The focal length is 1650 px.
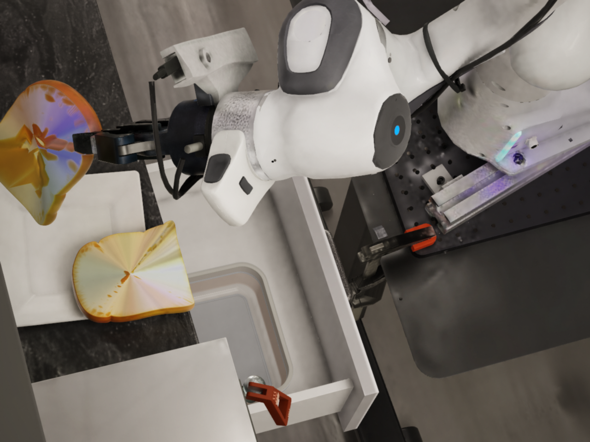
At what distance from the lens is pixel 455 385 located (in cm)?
287.8

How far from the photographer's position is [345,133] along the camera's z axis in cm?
151.2

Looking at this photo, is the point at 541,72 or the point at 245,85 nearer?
the point at 541,72

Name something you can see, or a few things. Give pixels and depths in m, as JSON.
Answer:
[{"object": "yellow bread slice", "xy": [137, 272], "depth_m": 1.918}]

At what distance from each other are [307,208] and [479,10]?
53.1 centimetres

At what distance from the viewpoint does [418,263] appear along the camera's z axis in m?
2.15

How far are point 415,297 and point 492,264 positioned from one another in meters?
0.11

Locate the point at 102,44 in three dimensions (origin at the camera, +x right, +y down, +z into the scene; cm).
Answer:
(-24.2, -22.2, 207.4)

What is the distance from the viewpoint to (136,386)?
144.7cm

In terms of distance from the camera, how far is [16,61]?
204.9 cm

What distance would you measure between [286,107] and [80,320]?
50.3cm

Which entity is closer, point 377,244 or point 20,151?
point 20,151

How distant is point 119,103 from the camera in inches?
80.52

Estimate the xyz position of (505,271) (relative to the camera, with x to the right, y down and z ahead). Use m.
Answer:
(0.275, 0.066, 2.156)

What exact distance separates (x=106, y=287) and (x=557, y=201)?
638mm

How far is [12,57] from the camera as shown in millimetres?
2050

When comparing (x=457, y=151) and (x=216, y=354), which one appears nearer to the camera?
(x=216, y=354)

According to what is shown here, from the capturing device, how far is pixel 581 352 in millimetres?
2932
